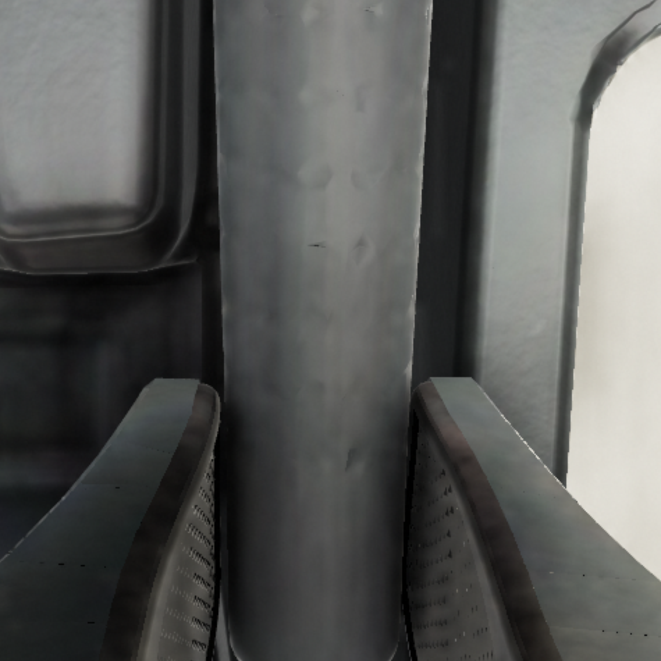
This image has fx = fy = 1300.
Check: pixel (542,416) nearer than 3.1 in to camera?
No.

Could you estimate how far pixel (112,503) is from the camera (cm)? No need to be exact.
About 10 cm.

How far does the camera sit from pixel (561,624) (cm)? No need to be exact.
About 8 cm.

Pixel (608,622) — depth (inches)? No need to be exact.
Maybe 3 in.

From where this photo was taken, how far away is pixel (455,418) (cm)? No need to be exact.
Looks like 11 cm.

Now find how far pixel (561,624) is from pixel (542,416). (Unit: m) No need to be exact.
It comes to 0.05 m.

